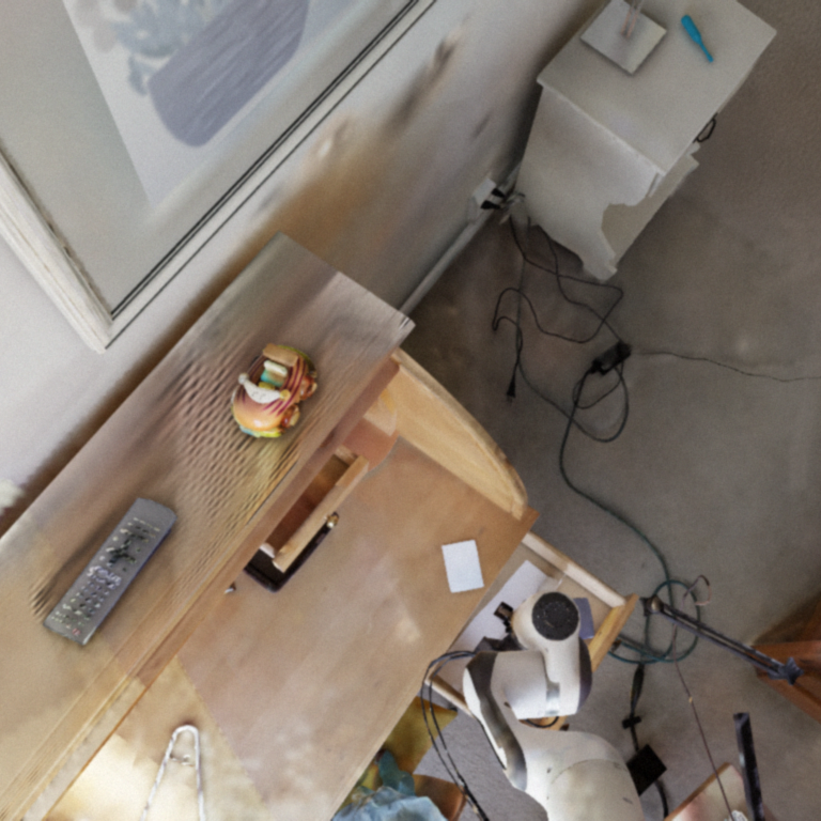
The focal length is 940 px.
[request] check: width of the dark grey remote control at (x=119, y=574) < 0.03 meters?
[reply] Nope
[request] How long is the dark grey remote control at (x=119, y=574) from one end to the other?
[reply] Roughly 0.19 meters
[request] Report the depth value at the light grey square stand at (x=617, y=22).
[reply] Roughly 2.15 meters
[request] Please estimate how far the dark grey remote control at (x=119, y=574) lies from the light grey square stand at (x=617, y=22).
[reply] Roughly 1.64 meters
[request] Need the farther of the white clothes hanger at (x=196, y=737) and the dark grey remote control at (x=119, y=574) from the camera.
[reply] The white clothes hanger
